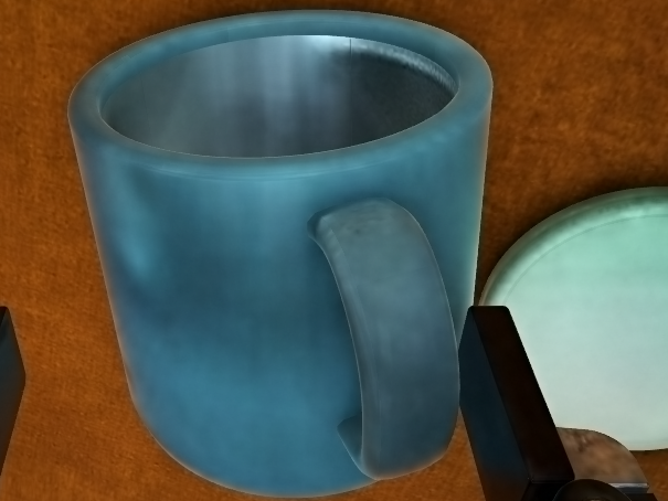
Query: Out of the spot at x=566, y=387 and the blue mug at pixel x=310, y=162, which one is the farther away? Tell me briefly.
Result: That would be the spot at x=566, y=387.
Query: Measure the straight-line distance from the blue mug at pixel x=310, y=162 to the spot at x=414, y=64. I need it in inches. Tell me briefly.
Result: About 2.5 inches.
Query: The spot at x=283, y=213 or the spot at x=542, y=254, farther from camera? Tell me briefly.
Result: The spot at x=542, y=254 is further away.
Query: Is the spot at x=112, y=23 located more distant from the camera compared to the spot at x=439, y=129?
Result: yes
